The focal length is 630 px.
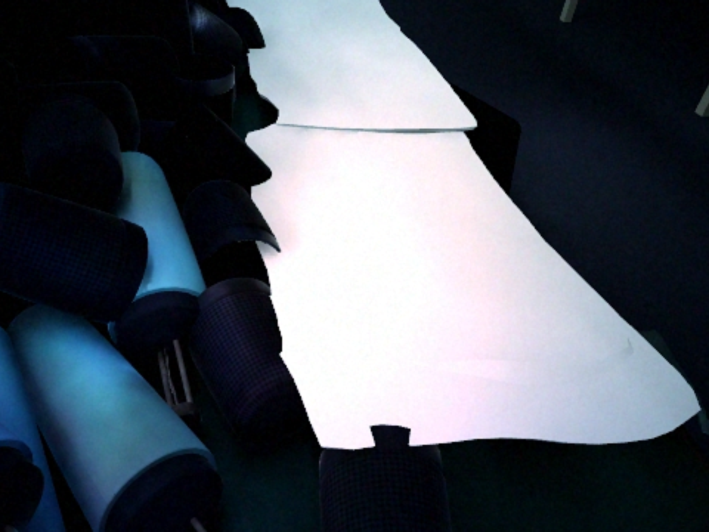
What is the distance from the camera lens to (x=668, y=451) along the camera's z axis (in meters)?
0.231

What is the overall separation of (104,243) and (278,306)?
60 mm

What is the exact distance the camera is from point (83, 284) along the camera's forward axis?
0.627 ft

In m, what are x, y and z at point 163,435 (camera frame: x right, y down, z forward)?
(-0.051, 0.046, 0.167)

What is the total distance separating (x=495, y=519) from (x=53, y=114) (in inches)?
8.08

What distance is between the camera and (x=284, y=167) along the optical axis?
301 mm

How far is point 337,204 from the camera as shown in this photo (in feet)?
0.923

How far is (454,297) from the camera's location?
23.8cm

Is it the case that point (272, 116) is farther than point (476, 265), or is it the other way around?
point (272, 116)

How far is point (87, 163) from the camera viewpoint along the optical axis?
21.1 centimetres

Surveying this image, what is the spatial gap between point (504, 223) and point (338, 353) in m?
0.126

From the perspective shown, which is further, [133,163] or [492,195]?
[492,195]

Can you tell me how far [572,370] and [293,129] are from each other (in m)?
0.189

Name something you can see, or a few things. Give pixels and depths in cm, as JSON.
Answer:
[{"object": "dark cap", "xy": [2, 254], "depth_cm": 17.6}, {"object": "black cap", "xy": [237, 308], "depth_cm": 20.6}]

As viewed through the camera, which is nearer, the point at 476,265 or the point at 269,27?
the point at 476,265

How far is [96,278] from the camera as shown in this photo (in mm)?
193

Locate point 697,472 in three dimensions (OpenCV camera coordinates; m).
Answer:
(0.118, 0.071, 0.226)

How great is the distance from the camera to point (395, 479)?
0.165 meters
